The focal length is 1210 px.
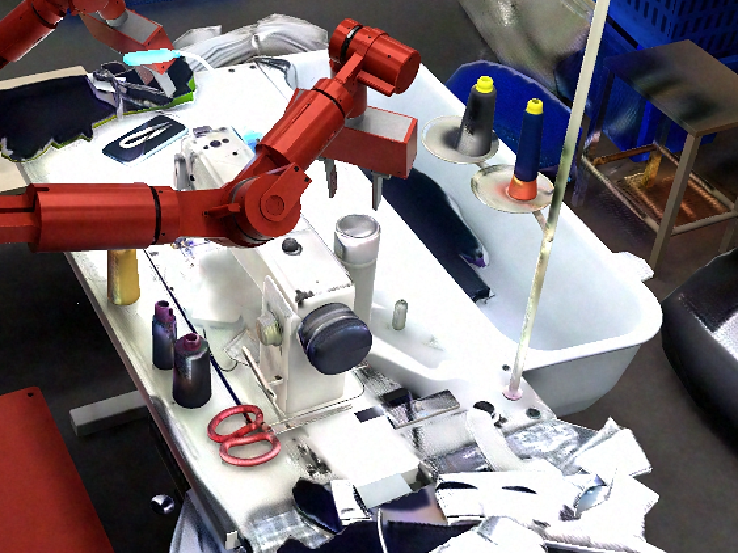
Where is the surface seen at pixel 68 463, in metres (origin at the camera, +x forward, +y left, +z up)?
(2.059, 0.515, -0.320)

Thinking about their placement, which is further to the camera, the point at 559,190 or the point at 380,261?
the point at 380,261

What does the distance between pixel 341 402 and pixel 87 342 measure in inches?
46.40

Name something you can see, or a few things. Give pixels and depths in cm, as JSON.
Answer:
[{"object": "blue thread cone", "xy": [524, 164], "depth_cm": 153.8}, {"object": "red handled scissors", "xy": [228, 439], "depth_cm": 157.6}, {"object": "dark thread cones", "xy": [190, 368], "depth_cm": 158.0}]

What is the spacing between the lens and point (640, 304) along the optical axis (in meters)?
1.943

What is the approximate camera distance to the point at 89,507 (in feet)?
6.528

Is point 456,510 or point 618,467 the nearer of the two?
point 456,510

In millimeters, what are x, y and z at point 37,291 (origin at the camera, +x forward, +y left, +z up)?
(2796, 771, -35)

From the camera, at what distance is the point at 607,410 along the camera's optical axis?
2.657 meters

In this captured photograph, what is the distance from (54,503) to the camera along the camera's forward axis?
78.33 inches

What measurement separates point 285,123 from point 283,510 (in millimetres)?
499

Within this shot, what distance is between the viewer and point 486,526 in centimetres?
147.1

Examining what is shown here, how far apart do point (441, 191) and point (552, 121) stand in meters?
0.945

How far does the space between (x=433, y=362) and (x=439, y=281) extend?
0.184 meters

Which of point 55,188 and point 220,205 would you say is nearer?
point 55,188

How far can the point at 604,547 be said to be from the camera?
1478mm

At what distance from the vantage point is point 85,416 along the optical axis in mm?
2458

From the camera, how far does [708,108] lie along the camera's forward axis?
9.272 ft
